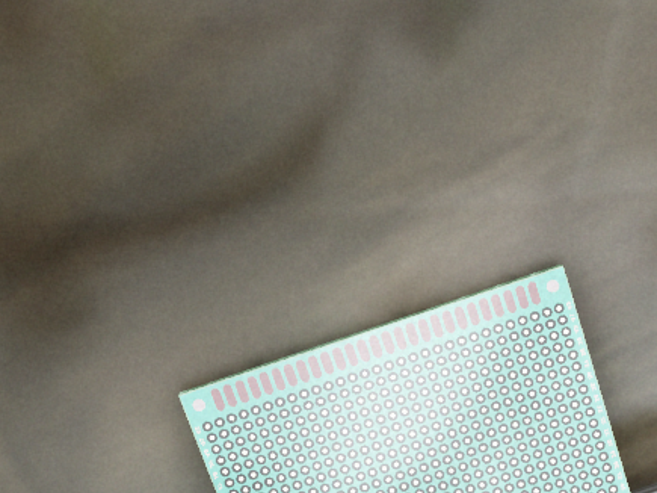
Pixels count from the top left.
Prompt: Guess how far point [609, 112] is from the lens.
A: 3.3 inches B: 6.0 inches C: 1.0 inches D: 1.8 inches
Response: B

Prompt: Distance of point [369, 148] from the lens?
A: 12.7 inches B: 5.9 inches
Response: B

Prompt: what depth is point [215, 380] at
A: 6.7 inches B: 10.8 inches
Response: A

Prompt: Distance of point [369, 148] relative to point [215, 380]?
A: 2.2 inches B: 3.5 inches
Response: A

